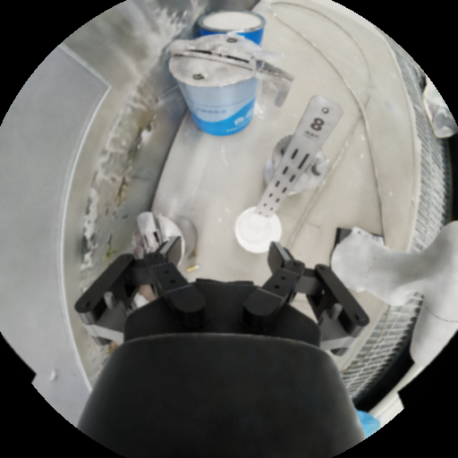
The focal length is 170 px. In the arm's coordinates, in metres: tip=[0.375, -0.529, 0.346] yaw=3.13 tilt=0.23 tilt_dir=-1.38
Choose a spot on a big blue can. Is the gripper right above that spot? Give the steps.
Big blue can: pixel (220, 71)
Where the gripper would land: (230, 225)
Offset right in the image ≈ -0.030 m
Offset up in the image ≈ 0.274 m
Image right, in the arm's axes = (cos(yaw), sin(yaw)) = (cos(3.13), sin(3.13)) = (-1.000, 0.012)
Image up, in the arm's axes = (-sin(yaw), cos(yaw)) = (-0.012, -1.000)
Move = offset right * image right + offset up * image up = -0.030 * (-1.000, 0.012) + 0.274 * (-0.012, -1.000) = (0.027, -0.274) m
Goal = tip + move = (0.375, -0.529) + (0.027, -0.274) = (0.402, -0.803) m
Length of the move = sqrt(0.027^2 + (-0.274)^2) = 0.275 m
Lined up (within 0.02 m)? 0.275 >= 0.02, so no
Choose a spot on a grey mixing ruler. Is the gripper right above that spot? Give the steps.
Grey mixing ruler: pixel (314, 127)
Where the gripper would land: (230, 225)
Offset right in the image ≈ 0.082 m
Offset up in the image ≈ 0.125 m
Image right, in the arm's axes = (cos(yaw), sin(yaw)) = (cos(3.13), sin(3.13)) = (-1.000, 0.012)
Image up, in the arm's axes = (-sin(yaw), cos(yaw)) = (-0.012, -1.000)
Move = offset right * image right + offset up * image up = 0.082 * (-1.000, 0.012) + 0.125 * (-0.012, -1.000) = (-0.084, -0.124) m
Goal = tip + move = (0.375, -0.529) + (-0.084, -0.124) = (0.291, -0.653) m
Length of the move = sqrt((-0.084)^2 + (-0.124)^2) = 0.150 m
Lined up (within 0.02 m)? 0.150 >= 0.02, so no
